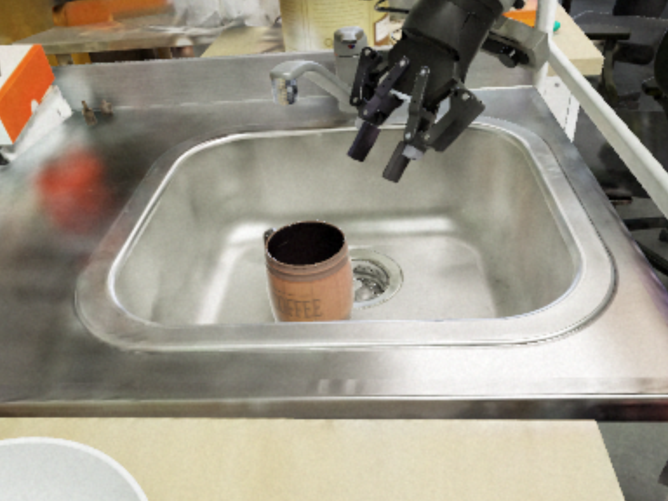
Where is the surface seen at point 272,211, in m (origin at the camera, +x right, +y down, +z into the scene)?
(-0.086, -0.054, 0.769)

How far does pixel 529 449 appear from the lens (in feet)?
1.049

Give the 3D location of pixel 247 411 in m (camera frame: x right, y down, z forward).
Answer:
(-0.058, 0.109, 0.377)

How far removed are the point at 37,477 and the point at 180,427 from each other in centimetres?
8.7

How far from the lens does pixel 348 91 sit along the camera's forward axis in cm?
65.6

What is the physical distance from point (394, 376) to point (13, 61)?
26.05 inches

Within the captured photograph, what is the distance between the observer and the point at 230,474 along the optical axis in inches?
12.76

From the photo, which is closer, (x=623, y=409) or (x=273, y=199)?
(x=623, y=409)

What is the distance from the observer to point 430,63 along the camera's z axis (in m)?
0.496

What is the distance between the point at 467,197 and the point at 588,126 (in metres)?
1.129

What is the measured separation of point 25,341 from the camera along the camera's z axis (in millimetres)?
435

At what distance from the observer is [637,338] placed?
0.385m

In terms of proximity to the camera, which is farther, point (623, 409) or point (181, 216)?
point (181, 216)

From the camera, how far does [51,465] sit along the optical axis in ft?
0.913

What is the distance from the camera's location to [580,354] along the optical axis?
1.241 feet

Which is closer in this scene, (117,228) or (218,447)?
(218,447)

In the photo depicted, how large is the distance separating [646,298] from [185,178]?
1.657 ft
